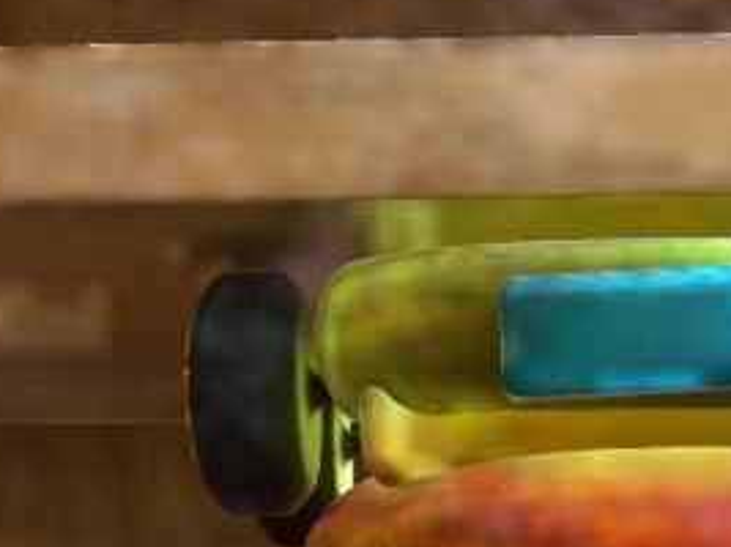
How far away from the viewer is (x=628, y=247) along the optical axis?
0.158 meters

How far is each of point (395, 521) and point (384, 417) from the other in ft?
0.034

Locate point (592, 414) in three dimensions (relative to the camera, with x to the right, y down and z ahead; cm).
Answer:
(2.2, 1.4, 16.4)

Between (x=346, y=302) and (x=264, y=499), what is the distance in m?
0.027

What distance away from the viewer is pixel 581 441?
16.4 cm

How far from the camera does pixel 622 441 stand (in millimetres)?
163

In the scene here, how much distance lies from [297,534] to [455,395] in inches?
2.82

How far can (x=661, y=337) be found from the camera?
5.98 inches

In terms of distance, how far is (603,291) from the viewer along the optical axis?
0.154 metres

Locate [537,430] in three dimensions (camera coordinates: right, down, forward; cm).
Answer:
(1.7, 1.5, 16.4)

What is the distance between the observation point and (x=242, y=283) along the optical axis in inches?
7.40

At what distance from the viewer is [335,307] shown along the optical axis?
173mm

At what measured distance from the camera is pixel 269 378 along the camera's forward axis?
18.0 cm

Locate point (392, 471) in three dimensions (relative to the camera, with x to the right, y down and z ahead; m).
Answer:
(0.003, 0.020, 0.166)

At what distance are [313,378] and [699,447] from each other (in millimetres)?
48

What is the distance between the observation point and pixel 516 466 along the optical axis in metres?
0.161
